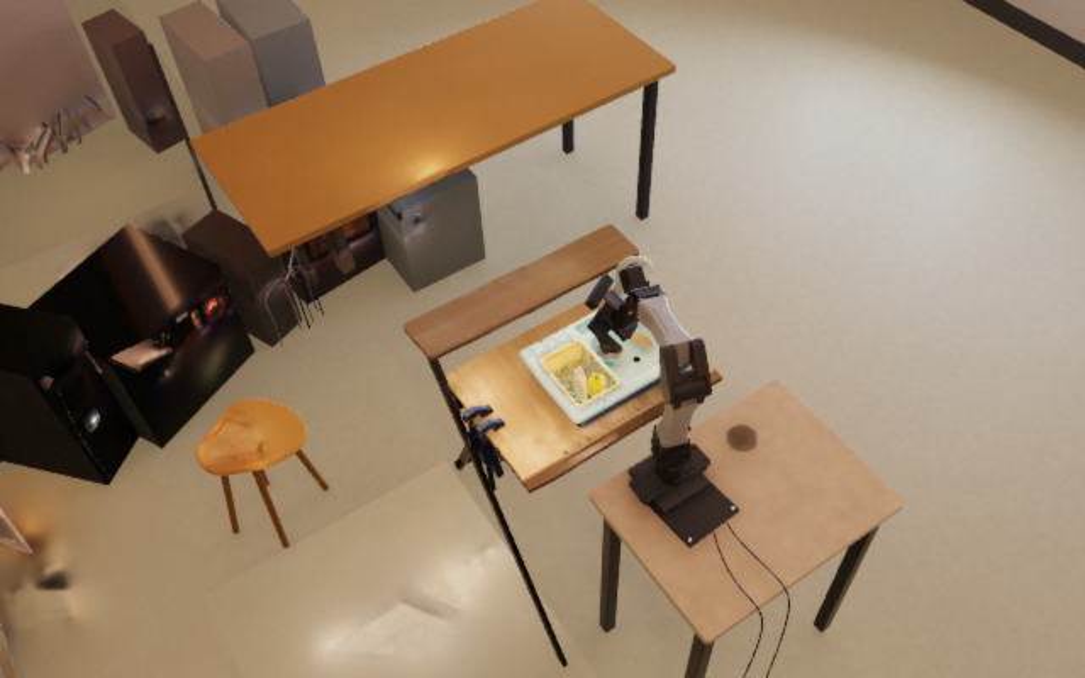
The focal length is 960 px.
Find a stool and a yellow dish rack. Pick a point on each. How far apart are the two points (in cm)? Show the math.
Stool: at (272, 438), depth ≈ 274.0 cm
Yellow dish rack: at (548, 365), depth ≈ 239.4 cm
Gap across the image ≈ 81.9 cm
Depth gap = 274.0 − 239.4 = 34.6 cm
Total distance = √(gap across the image² + depth gap²) = √(81.9² + 34.6²) = 88.9 cm
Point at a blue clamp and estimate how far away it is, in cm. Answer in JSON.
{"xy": [489, 455], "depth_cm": 241.1}
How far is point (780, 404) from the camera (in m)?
2.426
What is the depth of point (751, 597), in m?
2.100
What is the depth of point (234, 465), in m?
2.686
